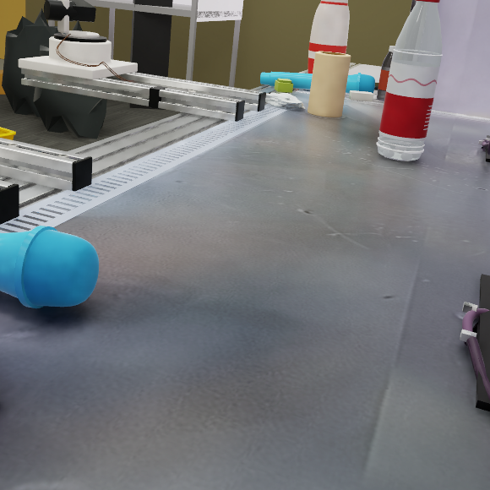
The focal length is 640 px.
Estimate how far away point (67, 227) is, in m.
0.521
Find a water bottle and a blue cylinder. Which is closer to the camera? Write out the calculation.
Water bottle: pixel (416, 104), depth ≈ 80.2 cm
Blue cylinder: pixel (62, 272), depth ≈ 36.6 cm
Compare the depths: 36.6 < 80.2
Closer: blue cylinder
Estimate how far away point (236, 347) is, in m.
0.372
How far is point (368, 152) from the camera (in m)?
0.866
